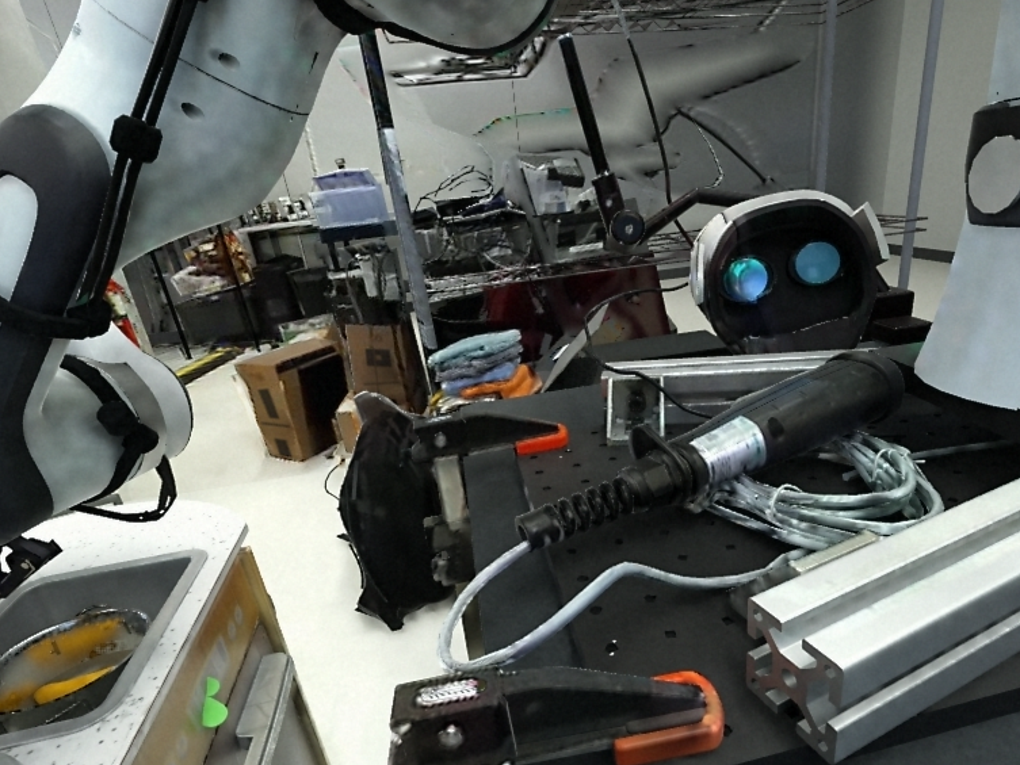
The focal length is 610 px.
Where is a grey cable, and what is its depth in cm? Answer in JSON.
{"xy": [885, 477], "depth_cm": 31.5}
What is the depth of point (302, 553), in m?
1.752
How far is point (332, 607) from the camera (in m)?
1.503
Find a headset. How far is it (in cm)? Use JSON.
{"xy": [761, 301], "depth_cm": 55.0}
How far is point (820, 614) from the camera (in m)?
0.208
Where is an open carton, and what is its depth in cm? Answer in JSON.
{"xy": [293, 400], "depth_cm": 233.5}
